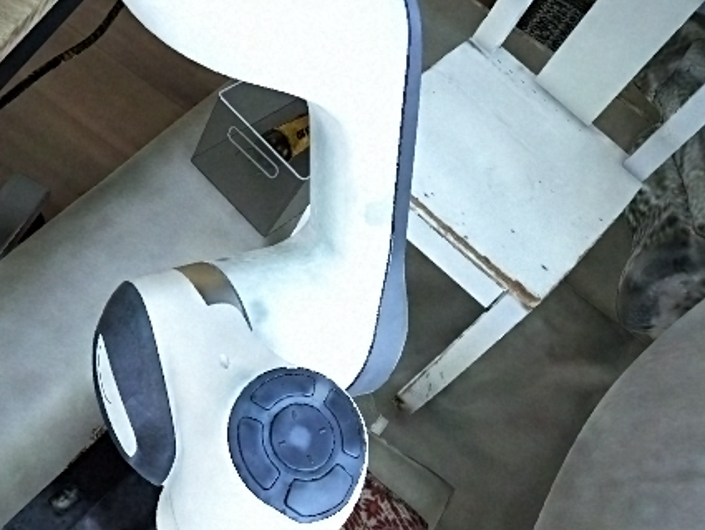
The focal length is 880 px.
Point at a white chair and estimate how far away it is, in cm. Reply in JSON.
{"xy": [506, 175], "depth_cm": 96.5}
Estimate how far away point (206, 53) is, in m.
0.340
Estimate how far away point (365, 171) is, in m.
0.429
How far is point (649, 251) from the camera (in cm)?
110.6
